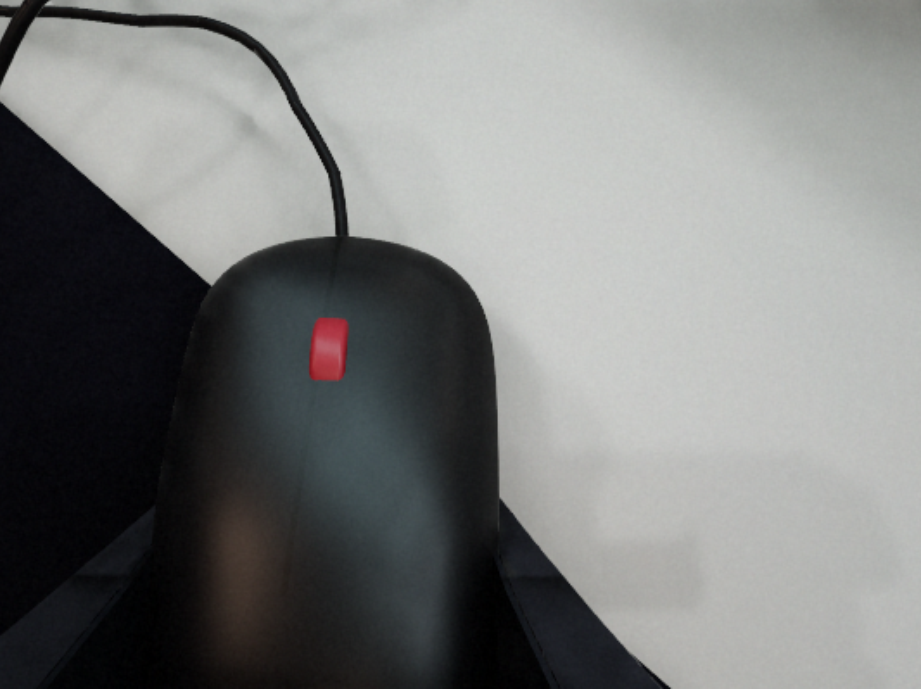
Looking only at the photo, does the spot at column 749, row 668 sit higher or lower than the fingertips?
In the photo, the spot at column 749, row 668 appears lower than the fingertips.
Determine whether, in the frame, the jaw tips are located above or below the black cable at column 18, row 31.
The jaw tips appear below the black cable at column 18, row 31 in the frame.
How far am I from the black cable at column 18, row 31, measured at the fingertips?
It measures 4.2 in.
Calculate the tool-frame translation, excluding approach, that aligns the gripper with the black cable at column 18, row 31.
You'd move 2.3 in to the left and 3.1 in up.
